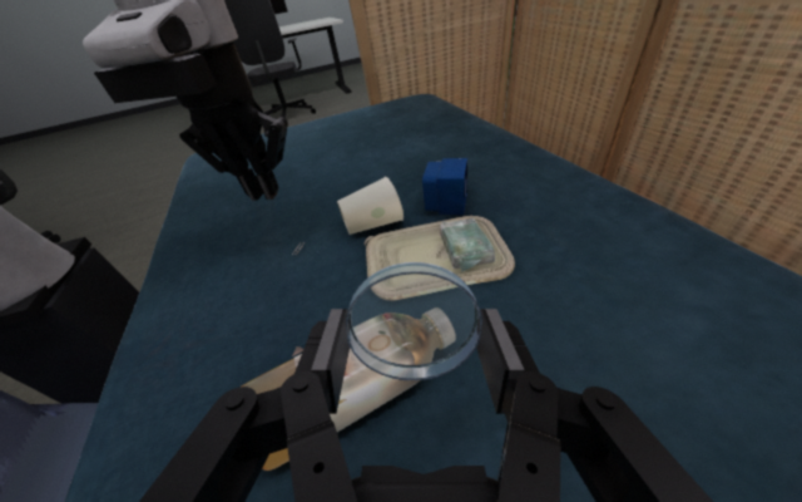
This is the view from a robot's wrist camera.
The side of the gripper that the white paper cup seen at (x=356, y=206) is on is the left.
In the photo, the blue block is found to the right of the gripper.
Distance from the fingertips to the green tissue packet: 0.264 m.
Projected onto the approach axis, the distance from the fingertips to the white paper cup comes to 0.311 m.
Projected onto the approach axis, the distance from the fingertips to the blue block comes to 0.336 m.
